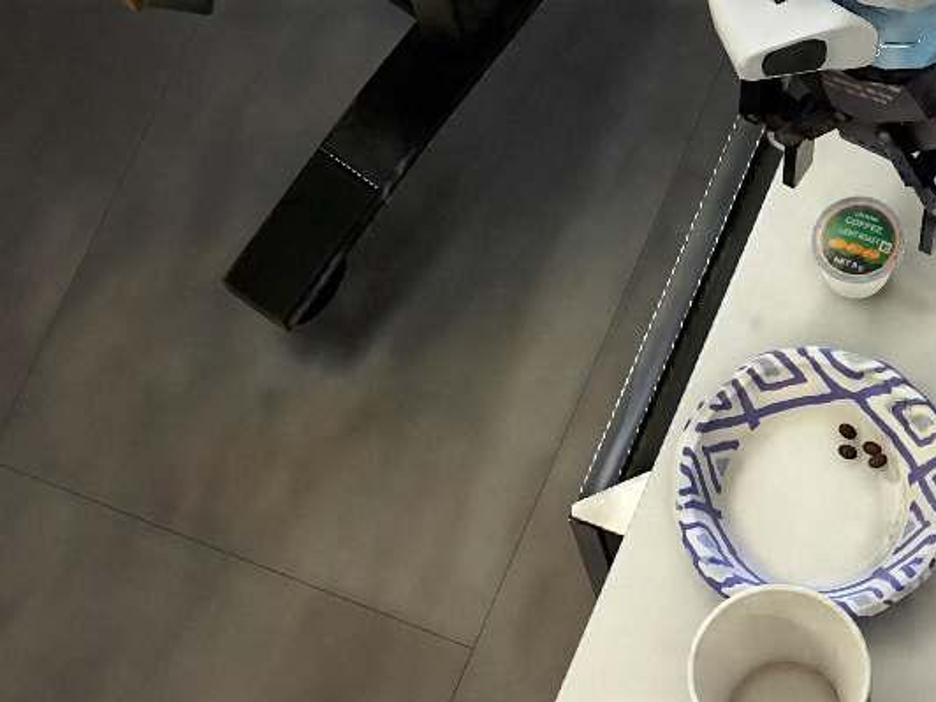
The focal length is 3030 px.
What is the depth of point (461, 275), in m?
2.619
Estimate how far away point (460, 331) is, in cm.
260.3
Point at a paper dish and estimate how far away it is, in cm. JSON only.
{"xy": [759, 428], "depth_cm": 164.7}
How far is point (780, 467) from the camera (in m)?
1.644
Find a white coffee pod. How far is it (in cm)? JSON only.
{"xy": [848, 226], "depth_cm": 163.7}
